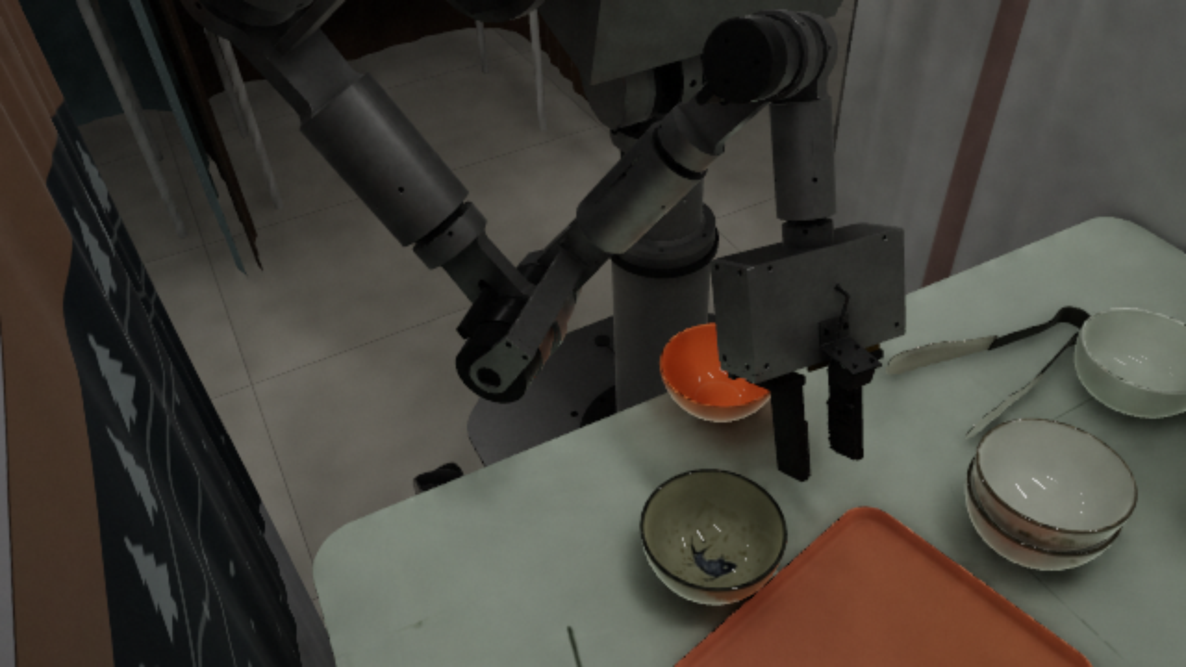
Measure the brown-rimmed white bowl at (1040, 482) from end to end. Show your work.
Actual size ≈ 11.7 cm
Edges: (974, 484), (1135, 484)
Size in the image = 1135 - 974 = 161 px
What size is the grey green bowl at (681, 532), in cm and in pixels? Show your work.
Actual size ≈ 11.6 cm
Edges: (661, 483), (763, 585)
Size in the image = sqrt((763 - 661)^2 + (585 - 483)^2) = 144 px
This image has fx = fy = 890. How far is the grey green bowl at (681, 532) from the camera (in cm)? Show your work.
Depth = focal length * actual size / size in the image = 890 * 11.6 / 144 = 71.7 cm
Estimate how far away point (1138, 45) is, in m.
0.985
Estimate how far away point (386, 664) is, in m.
0.682
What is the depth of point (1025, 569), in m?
0.721
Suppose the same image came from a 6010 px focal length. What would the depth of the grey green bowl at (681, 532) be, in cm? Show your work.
Depth = focal length * actual size / size in the image = 6010 * 11.6 / 144 = 484.1 cm
